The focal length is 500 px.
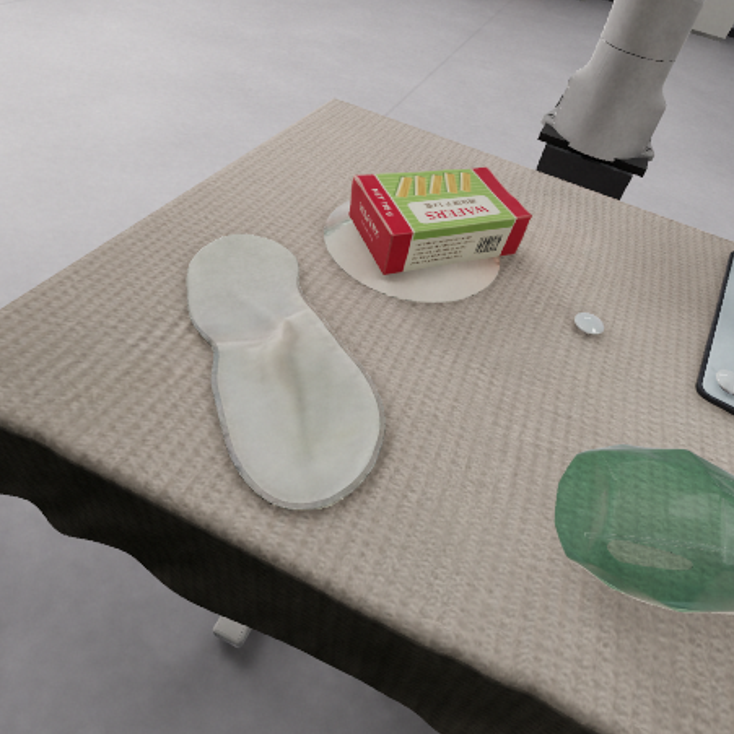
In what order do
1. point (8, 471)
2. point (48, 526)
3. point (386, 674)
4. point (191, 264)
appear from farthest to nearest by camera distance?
1. point (48, 526)
2. point (191, 264)
3. point (8, 471)
4. point (386, 674)

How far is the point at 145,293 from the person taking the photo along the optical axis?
439 mm

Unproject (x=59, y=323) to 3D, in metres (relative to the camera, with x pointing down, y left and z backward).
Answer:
(-0.037, 0.232, -0.409)

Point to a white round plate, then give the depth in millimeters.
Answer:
(430,287), 478 millimeters

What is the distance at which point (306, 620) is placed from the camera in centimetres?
35.1

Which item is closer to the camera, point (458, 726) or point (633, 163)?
point (458, 726)

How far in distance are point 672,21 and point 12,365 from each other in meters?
0.81

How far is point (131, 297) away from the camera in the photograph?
0.43 m

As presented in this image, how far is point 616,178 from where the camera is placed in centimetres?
72.4

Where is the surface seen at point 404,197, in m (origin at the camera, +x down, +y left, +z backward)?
(-0.165, -0.038, -0.473)

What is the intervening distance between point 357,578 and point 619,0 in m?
0.77

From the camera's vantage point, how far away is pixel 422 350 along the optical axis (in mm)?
434

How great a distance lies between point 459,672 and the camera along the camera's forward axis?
0.30 metres

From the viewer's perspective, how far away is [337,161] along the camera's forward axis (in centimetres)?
62.0

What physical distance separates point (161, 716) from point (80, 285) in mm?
748

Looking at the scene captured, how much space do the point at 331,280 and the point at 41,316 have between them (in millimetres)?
230

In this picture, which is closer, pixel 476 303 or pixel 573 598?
pixel 573 598

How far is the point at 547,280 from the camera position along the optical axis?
1.700 feet
